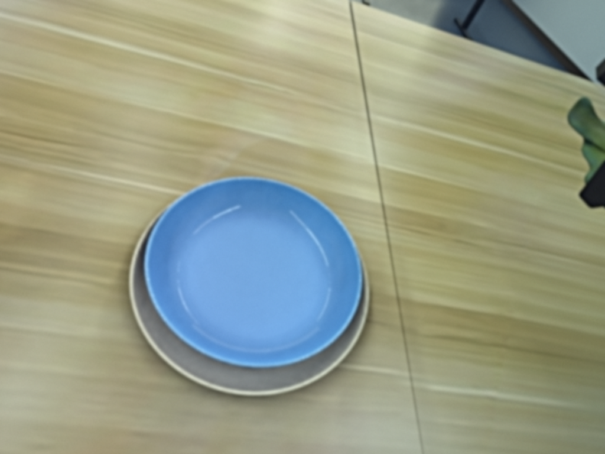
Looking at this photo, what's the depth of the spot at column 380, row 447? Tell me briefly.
Around 26.1 cm.

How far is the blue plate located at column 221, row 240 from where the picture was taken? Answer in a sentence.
It's roughly 32.7 cm from the lens.

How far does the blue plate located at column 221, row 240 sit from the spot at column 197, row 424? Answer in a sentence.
It's about 15.9 cm.

